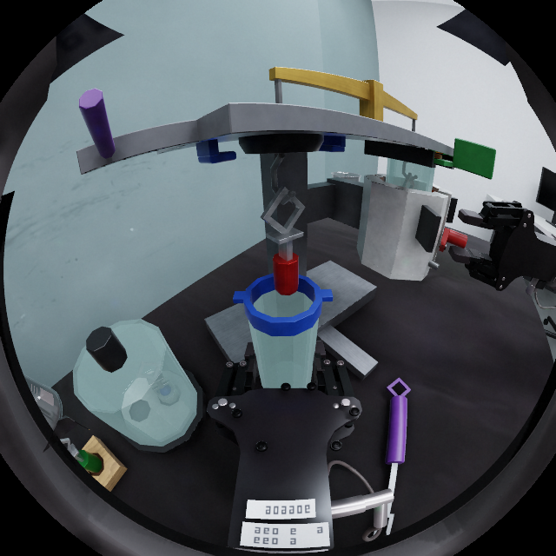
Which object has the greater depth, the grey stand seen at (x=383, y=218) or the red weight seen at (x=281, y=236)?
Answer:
grey stand
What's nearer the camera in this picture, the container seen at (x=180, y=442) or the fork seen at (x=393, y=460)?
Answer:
fork
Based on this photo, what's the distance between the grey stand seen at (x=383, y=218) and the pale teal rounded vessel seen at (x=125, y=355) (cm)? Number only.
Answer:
23.6
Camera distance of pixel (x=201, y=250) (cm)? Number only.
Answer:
65.1
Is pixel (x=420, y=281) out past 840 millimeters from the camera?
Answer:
Nope.
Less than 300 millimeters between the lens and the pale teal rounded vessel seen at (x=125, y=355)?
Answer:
Yep.
